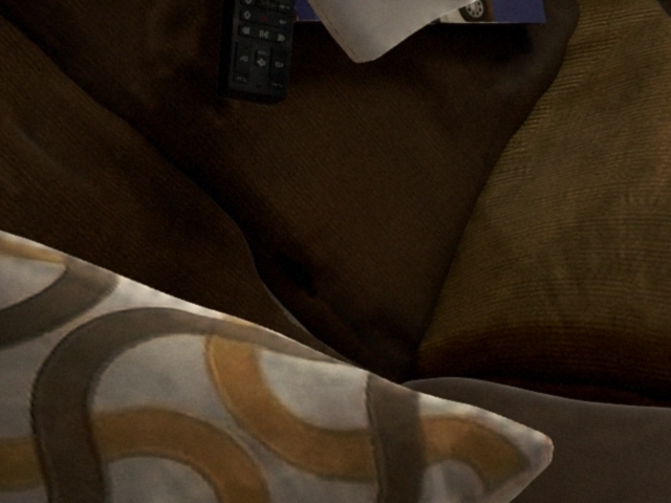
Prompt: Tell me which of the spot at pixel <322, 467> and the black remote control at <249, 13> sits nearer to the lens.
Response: The spot at pixel <322, 467>.

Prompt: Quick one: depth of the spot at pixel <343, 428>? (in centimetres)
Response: About 56.9 cm.

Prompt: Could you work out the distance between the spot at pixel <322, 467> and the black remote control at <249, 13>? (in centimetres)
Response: About 39.9 cm.

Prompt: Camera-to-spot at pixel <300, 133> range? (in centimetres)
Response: About 98.7 cm.

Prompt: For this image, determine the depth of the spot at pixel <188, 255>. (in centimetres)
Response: About 93.4 cm.

